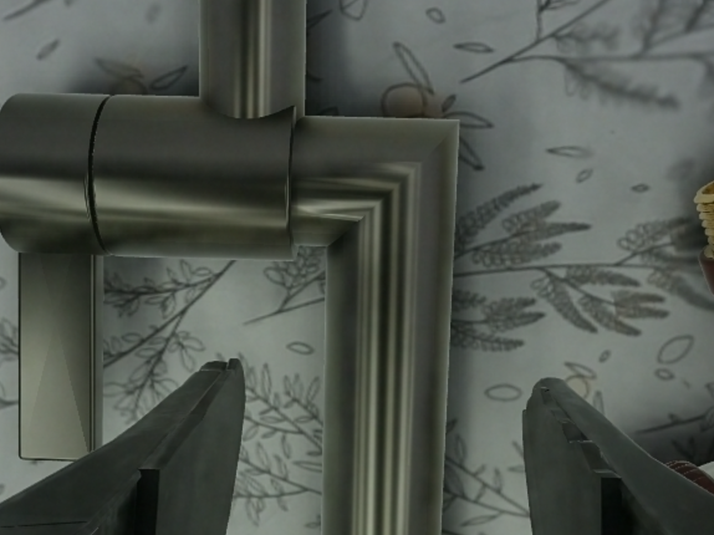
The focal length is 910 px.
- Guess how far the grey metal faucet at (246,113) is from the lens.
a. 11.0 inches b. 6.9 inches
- b
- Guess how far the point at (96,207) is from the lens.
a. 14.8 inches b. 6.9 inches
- b
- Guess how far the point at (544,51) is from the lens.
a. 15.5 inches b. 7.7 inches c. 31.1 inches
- b
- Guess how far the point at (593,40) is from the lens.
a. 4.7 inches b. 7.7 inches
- b
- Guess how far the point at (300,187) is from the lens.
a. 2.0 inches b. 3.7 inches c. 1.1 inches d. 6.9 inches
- d
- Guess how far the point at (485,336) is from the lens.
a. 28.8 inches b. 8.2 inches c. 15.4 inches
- b
